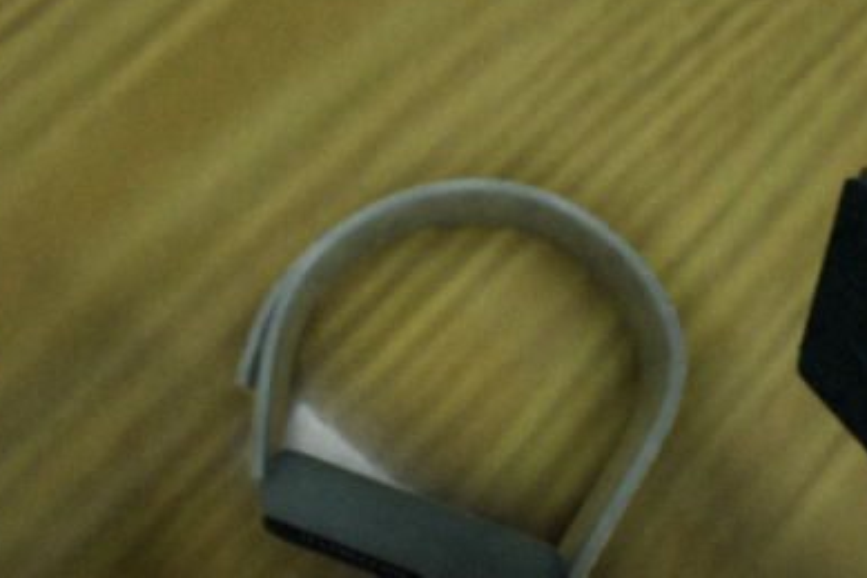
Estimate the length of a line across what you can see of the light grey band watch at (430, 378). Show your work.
True size ≈ 6.9 cm
Edges: (236, 378), (683, 378)
Size in the image = 683 - 236 = 447 px
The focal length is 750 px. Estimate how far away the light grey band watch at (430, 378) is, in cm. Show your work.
Distance = focal length * true size / size in the image = 750 * 6.9 / 447 = 11.6 cm
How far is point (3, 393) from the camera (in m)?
0.133
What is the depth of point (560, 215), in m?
0.126
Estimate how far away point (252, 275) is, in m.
0.139
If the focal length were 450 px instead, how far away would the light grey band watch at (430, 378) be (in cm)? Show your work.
Distance = focal length * true size / size in the image = 450 * 6.9 / 447 = 6.9 cm
